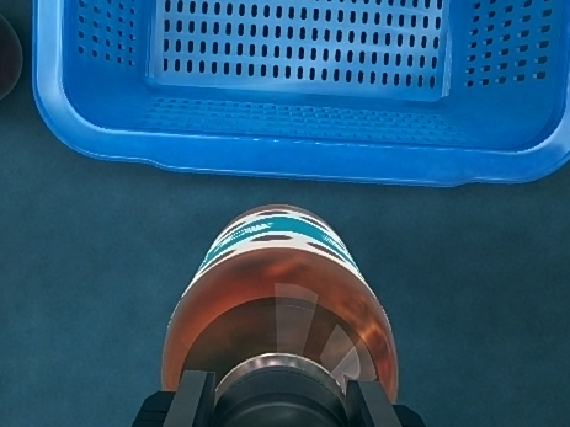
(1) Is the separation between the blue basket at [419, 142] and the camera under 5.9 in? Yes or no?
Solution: no
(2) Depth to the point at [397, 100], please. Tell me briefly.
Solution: The distance between the lens and the point at [397, 100] is 44 cm.
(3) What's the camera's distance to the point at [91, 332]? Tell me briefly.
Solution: The estimated depth of the point at [91, 332] from the camera is 45 cm.
